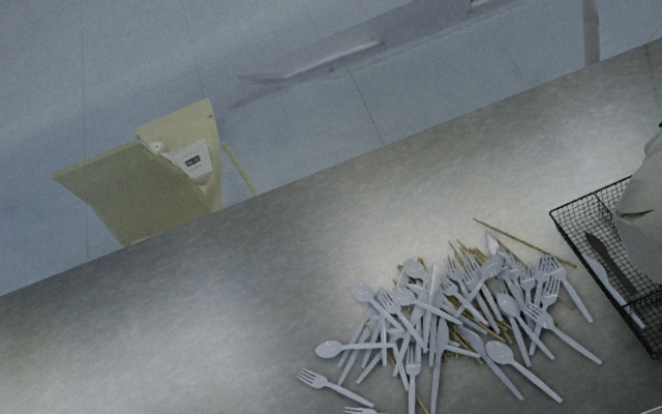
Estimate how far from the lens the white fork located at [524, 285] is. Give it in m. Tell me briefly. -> Maybe 1.28 metres.
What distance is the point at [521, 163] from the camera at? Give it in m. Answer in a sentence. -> Its depth is about 1.48 metres.
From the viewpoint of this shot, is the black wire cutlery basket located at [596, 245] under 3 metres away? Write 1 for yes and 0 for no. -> 1
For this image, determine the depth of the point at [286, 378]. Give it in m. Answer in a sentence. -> That's 1.31 metres.
